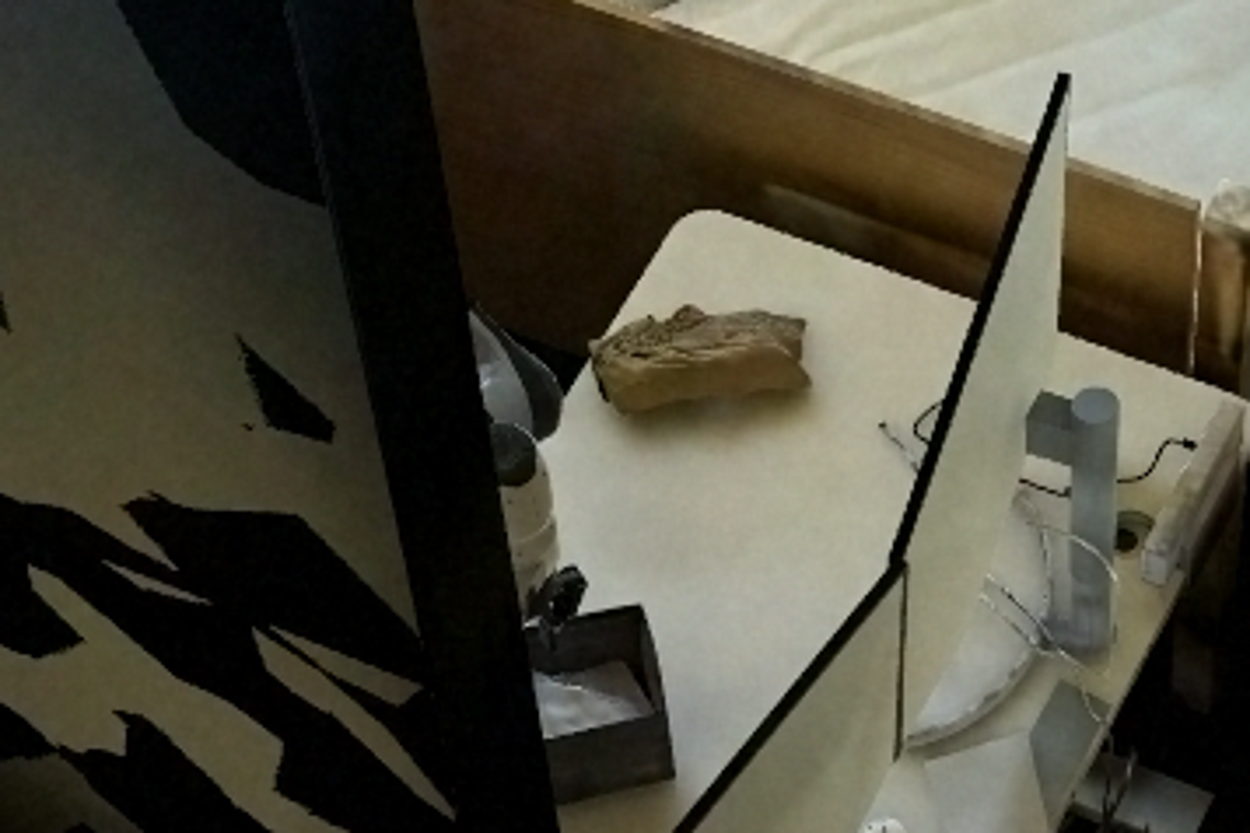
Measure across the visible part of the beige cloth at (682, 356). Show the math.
Real size ≈ 23.9 cm
Endpoints: (591, 370), (801, 338)
Size in the image = √((801 − 591)² + (370 − 338)²) = 212 px
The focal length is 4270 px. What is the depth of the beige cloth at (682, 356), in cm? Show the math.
Depth = focal length × real size ÷ size in the image = 4270 × 23.9 ÷ 212 = 481.4 cm
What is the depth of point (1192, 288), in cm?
481.6
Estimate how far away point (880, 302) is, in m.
4.880
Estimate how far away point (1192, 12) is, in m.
5.291
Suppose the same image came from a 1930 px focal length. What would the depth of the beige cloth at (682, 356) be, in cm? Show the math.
Depth = focal length × real size ÷ size in the image = 1930 × 23.9 ÷ 212 = 217.6 cm
